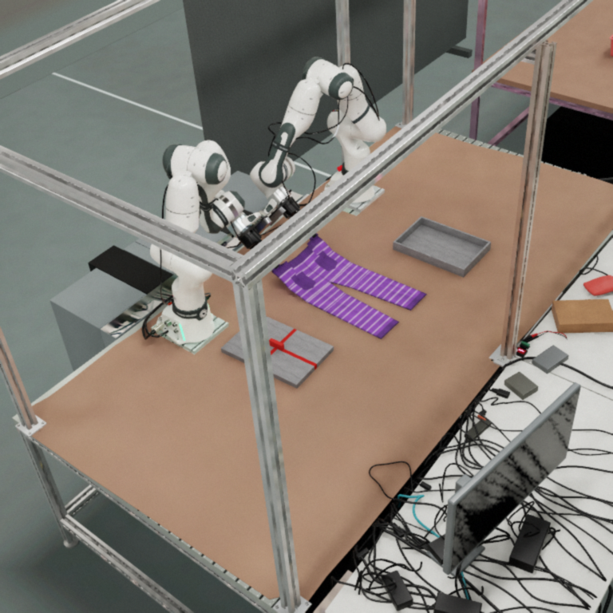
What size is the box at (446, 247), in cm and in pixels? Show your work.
Real span ~ 33.5 cm
Edges: (404, 231), (479, 260)
Apparent span = sqrt((479 - 404)**2 + (260 - 231)**2) = 80 px
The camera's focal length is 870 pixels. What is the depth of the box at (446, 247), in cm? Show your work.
Depth = focal length * real span / apparent span = 870 * 33.5 / 80 = 364.3 cm
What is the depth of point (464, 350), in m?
3.077
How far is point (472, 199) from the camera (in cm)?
377.0
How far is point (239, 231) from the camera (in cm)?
332.3
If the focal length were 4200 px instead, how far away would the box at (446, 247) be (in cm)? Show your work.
Depth = focal length * real span / apparent span = 4200 * 33.5 / 80 = 1758.8 cm
